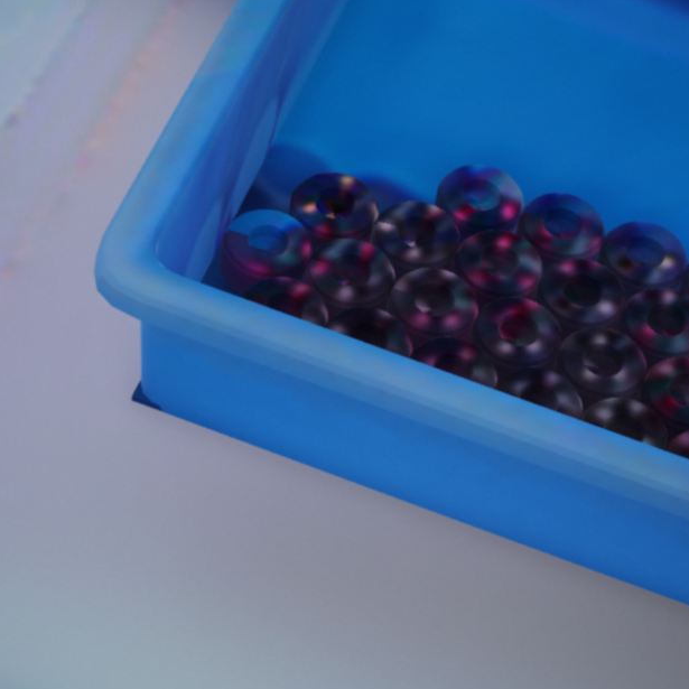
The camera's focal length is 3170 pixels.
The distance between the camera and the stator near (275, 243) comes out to one hundred twenty-five centimetres.
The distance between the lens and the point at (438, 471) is one hundred seventeen centimetres.
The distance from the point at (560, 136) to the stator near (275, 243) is fourteen centimetres.
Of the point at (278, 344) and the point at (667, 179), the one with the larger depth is the point at (667, 179).
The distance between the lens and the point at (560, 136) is one hundred thirty-one centimetres.
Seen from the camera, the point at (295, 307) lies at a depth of one hundred twenty-three centimetres.
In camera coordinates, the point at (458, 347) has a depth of one hundred twenty-two centimetres.
